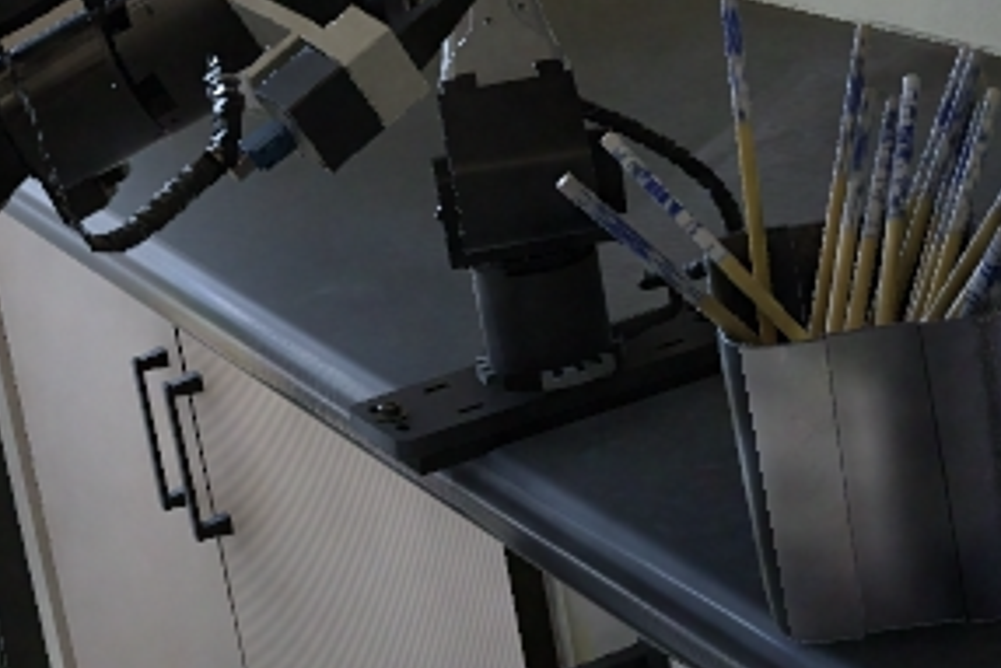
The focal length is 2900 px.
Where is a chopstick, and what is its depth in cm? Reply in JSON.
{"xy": [971, 82], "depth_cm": 122.9}
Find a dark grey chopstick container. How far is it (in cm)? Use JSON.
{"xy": [890, 452], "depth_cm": 110.2}
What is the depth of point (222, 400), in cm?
183.4
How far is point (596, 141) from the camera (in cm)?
137.9
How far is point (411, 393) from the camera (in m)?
1.43
